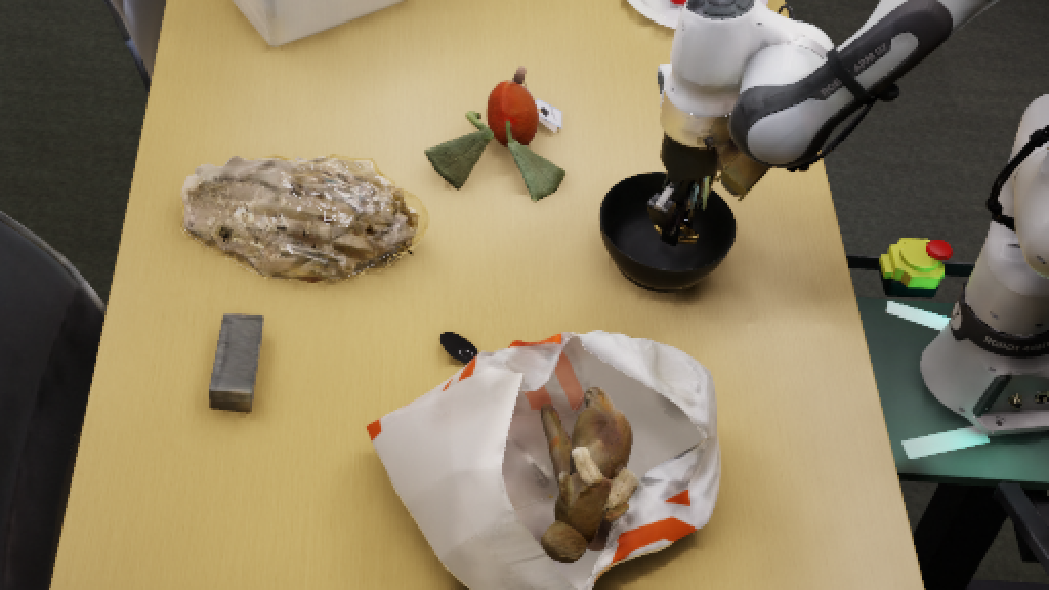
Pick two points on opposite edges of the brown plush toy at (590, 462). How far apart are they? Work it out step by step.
Physical size ~ 17.1 cm
Edges: (590, 387), (590, 551)
Size in the image = 551 - 387 = 164 px
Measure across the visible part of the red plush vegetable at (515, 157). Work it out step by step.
Physical size ~ 15.3 cm
Edges: (473, 110), (549, 194)
Size in the image = sqrt((549 - 473)**2 + (194 - 110)**2) = 113 px
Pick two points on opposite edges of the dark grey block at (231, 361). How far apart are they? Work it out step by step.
Physical size ~ 5.0 cm
Edges: (215, 359), (257, 365)
Size in the image = sqrt((257 - 215)**2 + (365 - 359)**2) = 42 px
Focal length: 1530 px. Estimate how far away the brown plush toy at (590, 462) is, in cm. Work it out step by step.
Depth = focal length * physical size / size in the image = 1530 * 17.1 / 164 = 159.5 cm
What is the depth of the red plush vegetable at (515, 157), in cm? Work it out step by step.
Depth = focal length * physical size / size in the image = 1530 * 15.3 / 113 = 207.2 cm
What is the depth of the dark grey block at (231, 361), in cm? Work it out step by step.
Depth = focal length * physical size / size in the image = 1530 * 5.0 / 42 = 182.1 cm
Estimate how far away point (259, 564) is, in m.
1.583
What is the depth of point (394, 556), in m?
1.604
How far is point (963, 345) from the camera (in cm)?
184.4
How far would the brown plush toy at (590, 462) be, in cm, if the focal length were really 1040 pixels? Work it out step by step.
Depth = focal length * physical size / size in the image = 1040 * 17.1 / 164 = 108.4 cm
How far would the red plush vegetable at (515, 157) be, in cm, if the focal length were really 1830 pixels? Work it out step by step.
Depth = focal length * physical size / size in the image = 1830 * 15.3 / 113 = 247.8 cm
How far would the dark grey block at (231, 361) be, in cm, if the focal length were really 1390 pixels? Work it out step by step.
Depth = focal length * physical size / size in the image = 1390 * 5.0 / 42 = 165.5 cm
